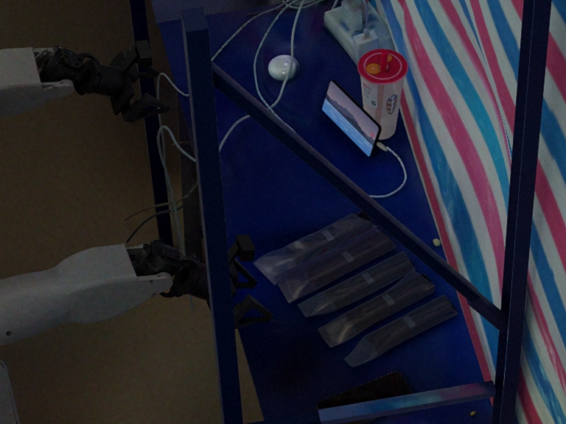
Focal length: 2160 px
Q1. Estimate depth: the cup at pixel column 385, row 87. A rough figure will do.
A1. 13 ft.

Q2. Estimate depth: the clear plastic sleeve at pixel column 360, row 227. A rough figure will do.
A2. 13 ft.

Q3. Estimate depth: the spot at column 43, row 336. A rough figure will do.
A3. 16 ft.

Q4. Estimate depth: the spot at column 216, row 153. A rough figure will do.
A4. 10 ft.

Q5. Estimate depth: the spot at column 393, row 54. A rough figure will do.
A5. 13 ft.

Q6. Estimate depth: the spot at column 172, row 321. A rough figure will do.
A6. 16 ft.

Q7. The clear plastic sleeve at pixel column 360, row 227 is how far from the cup at pixel column 385, row 87? A rough figure will do.
A7. 1 ft.

Q8. What is the distance between the camera and the spot at column 155, row 50? A rough figure will do.
A8. 18 ft.

